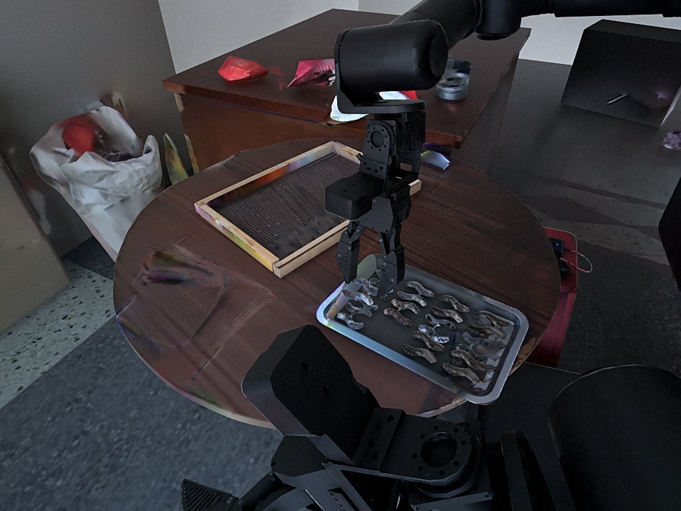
Input: Next: the spot at (411, 333) or the spot at (460, 60), which is closer to the camera?
Output: spot at (411, 333)
Input: What's the depth of the spot at (473, 431) in this frame in centimeters? A rough figure will do.
Output: 23
Input: Depth reading at the spot at (520, 18) in centimeters? A rough figure will do.
Output: 66
Input: please estimate depth for the spot at (410, 281)
Answer in centimeters. A rough figure will do.
Output: 78
Input: I want to know how far the spot at (511, 333) is from the camera. Answer in centimeters. A rough figure will do.
Output: 69
Input: The spot at (315, 396) is how far from the camera in centimeters? A rough figure will do.
Output: 24
